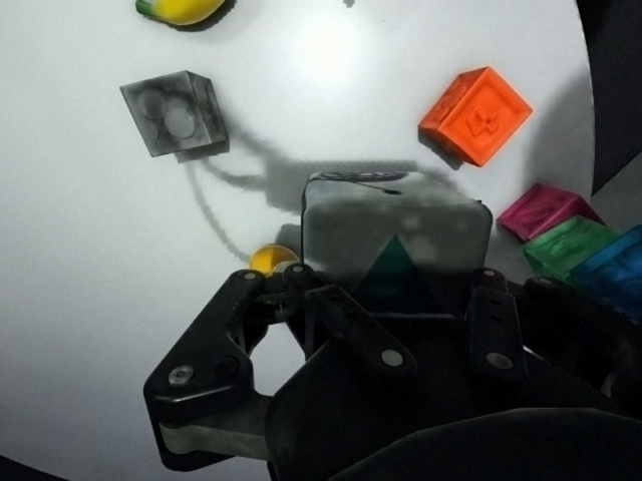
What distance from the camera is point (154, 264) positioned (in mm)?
341

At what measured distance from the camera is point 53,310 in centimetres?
36.9

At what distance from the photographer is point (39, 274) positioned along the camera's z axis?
1.139 feet

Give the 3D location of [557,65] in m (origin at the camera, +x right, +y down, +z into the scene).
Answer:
(0.215, -0.159, 0.258)

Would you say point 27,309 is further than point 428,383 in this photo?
Yes

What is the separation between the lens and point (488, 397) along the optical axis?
0.215 ft

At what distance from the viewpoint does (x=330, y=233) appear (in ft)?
0.370

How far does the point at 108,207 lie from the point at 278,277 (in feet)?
0.965

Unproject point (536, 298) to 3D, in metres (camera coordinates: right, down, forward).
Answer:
(0.083, 0.022, 0.109)

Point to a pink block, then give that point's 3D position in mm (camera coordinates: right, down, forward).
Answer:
(534, 212), at (213, -28, 284)

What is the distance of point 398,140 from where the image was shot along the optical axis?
285 mm

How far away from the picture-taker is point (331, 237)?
113 millimetres

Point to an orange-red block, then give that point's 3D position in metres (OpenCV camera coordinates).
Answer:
[493,115], at (0.138, -0.100, 0.228)

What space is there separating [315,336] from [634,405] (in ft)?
0.275

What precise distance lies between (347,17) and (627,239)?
0.277 m

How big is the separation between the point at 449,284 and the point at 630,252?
175 millimetres

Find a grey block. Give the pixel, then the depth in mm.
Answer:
(175, 117), 226 mm

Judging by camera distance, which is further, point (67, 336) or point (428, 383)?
point (67, 336)

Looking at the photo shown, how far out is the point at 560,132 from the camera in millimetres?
281

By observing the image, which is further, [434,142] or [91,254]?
[91,254]
